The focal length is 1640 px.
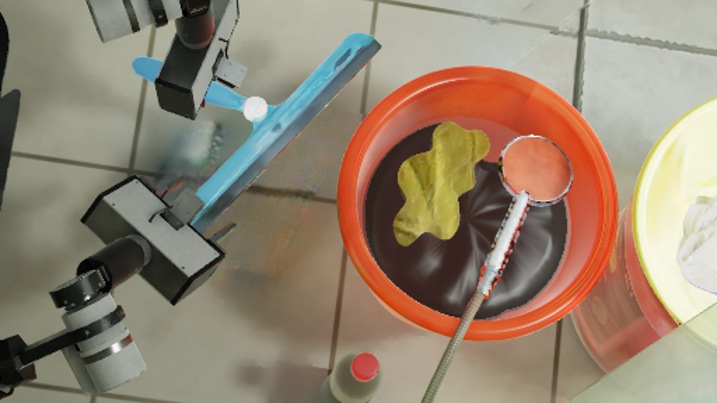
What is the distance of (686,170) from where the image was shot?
6.348 ft

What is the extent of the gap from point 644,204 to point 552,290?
7.82 inches

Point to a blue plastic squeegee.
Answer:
(256, 151)

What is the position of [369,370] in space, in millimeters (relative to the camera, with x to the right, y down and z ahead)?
(12, 198, 1925)

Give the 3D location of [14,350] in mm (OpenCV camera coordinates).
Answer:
(-355, 154, 1694)

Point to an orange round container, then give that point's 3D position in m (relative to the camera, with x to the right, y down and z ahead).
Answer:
(478, 97), at (0.147, -0.128, 2.017)

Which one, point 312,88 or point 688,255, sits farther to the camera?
point 312,88

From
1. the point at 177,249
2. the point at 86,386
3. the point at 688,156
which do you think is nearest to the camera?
the point at 86,386

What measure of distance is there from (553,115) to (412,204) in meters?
0.203

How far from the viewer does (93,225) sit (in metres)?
1.810

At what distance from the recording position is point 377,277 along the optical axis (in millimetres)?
1892

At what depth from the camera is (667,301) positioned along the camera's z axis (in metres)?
1.796

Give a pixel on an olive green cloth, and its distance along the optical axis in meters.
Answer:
(425, 193), 1.994 meters

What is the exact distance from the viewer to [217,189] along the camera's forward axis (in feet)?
6.458

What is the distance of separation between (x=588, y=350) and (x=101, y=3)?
860mm

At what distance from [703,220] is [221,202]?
0.568 meters

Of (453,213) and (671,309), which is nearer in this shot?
(671,309)

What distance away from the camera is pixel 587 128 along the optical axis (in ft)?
6.483

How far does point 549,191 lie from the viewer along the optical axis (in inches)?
77.96

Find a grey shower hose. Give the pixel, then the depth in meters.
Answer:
(443, 364), 1.867 meters

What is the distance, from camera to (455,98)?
6.616ft
